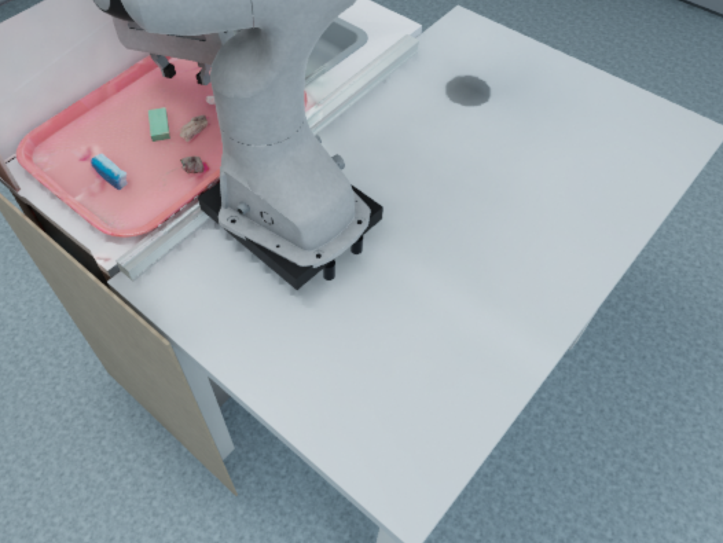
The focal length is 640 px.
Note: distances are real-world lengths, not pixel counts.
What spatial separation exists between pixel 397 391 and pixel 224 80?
1.402 ft

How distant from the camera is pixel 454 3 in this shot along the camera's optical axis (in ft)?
8.272

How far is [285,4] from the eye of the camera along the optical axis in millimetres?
634

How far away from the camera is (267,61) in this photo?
2.278 feet

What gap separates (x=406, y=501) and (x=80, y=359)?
1.163 meters

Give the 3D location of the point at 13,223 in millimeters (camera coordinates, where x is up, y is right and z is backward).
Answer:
(81, -591, -1051)

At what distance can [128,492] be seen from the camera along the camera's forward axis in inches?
55.98

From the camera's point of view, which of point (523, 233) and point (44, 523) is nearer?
point (523, 233)

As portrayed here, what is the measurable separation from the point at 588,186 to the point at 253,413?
61.6cm

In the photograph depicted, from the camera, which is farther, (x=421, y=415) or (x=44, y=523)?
(x=44, y=523)

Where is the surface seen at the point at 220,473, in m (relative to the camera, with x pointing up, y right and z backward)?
(-0.430, -0.302, -1.347)

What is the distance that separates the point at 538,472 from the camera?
1492 mm

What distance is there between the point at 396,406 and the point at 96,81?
0.734m

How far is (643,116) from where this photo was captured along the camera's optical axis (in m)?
1.112

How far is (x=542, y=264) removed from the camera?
930 millimetres

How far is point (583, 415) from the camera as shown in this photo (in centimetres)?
157.5

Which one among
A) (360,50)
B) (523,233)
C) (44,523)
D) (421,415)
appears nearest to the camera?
(421,415)

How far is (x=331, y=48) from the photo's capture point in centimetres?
125.2

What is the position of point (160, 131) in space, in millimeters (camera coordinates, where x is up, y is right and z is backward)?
(223, -323, -1007)

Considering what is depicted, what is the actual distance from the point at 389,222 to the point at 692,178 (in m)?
0.480

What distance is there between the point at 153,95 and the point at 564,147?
689 millimetres

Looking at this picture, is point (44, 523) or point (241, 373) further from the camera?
point (44, 523)

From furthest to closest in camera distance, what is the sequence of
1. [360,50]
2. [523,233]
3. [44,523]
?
[44,523] > [360,50] > [523,233]
